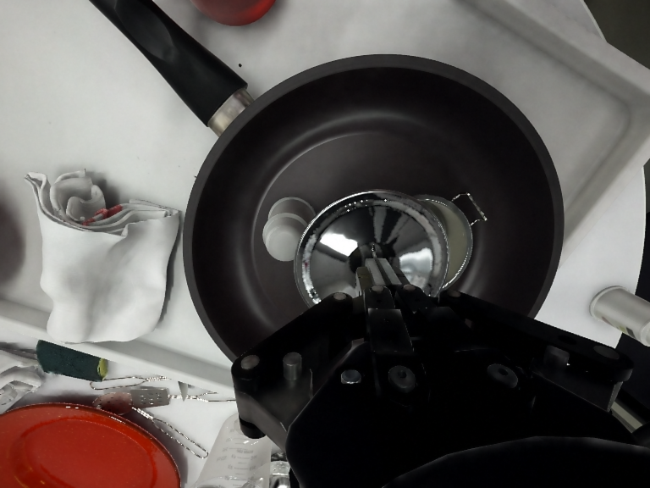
Input: How far does the small slotted spatula at pixel x=163, y=394 lie from the point of view of this shot? Use inches. Digits only.
Output: 13.4
Input: Is the camera more than 6 inches away from the white shaker at pixel x=631, y=308?
Output: Yes
Input: Report the point-to-point distance between the white cloth at pixel x=122, y=250 and the white shaker at pixel x=631, y=308. Use inches. Digits only.
Output: 19.6
Input: Which is nearer to us in this shot, the point at x=19, y=264 or the white cloth at pixel x=122, y=250?
Output: white cloth at pixel x=122, y=250
Input: Please compute the straight-line distance between the small slotted spatula at pixel x=163, y=394 and the point at x=51, y=309. Use inches. Digits only.
Output: 6.2
Input: Pick the nearer of the point at x=136, y=226 and the point at x=51, y=309.
Output: point at x=136, y=226
